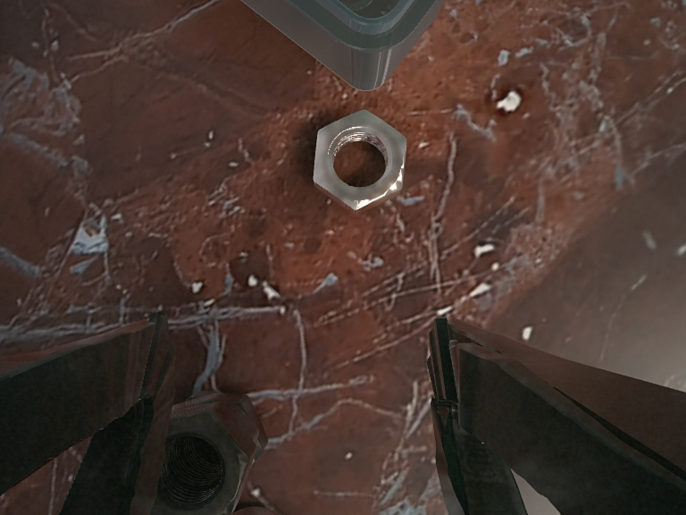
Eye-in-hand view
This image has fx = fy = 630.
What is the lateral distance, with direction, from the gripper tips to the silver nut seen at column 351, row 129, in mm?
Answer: Right: 8 millimeters
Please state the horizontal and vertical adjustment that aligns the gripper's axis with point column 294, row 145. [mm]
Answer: Left: 8 millimeters; up: 16 millimeters
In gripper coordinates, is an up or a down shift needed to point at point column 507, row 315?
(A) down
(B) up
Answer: A
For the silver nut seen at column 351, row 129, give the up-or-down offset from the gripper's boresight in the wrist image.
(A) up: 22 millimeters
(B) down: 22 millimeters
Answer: A
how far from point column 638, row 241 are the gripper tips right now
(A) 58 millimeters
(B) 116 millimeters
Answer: B
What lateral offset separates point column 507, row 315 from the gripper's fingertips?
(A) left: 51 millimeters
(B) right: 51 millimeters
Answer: B
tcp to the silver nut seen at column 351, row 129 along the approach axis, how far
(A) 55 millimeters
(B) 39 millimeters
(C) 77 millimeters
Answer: C
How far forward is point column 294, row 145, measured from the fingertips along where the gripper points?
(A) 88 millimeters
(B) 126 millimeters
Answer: A
